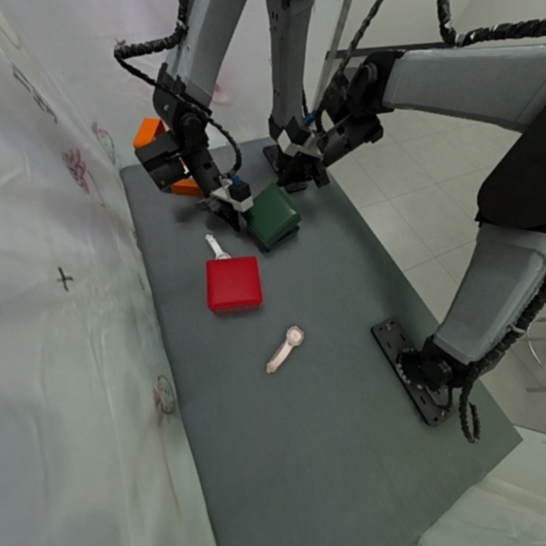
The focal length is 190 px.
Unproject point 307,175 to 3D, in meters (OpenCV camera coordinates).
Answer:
(0.069, -0.208, 0.403)

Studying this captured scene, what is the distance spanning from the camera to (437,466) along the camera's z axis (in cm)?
36.8

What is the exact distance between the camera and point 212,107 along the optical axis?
0.51 metres

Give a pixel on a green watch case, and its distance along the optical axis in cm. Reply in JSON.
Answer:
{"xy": [271, 206], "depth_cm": 41.1}

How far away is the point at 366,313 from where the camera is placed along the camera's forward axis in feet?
1.51

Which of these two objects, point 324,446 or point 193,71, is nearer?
point 193,71

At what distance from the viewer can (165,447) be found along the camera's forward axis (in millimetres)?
241

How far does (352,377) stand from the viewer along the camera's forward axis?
1.327 feet

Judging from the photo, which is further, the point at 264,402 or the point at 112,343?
the point at 264,402

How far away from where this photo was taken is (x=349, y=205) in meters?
0.59

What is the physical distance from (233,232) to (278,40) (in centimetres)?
35.2

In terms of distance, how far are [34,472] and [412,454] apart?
0.52 meters

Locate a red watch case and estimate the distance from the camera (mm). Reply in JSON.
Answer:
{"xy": [224, 276], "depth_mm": 365}

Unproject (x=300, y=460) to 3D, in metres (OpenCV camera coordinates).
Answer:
(0.045, 0.329, 0.340)

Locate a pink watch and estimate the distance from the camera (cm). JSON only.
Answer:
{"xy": [295, 333], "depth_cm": 40.6}

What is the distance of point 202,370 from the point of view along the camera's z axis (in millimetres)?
368

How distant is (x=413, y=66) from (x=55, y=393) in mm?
483

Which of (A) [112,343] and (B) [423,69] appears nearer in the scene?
(A) [112,343]

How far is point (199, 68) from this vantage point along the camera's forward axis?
0.26 m

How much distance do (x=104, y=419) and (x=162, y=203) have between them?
1.612 ft
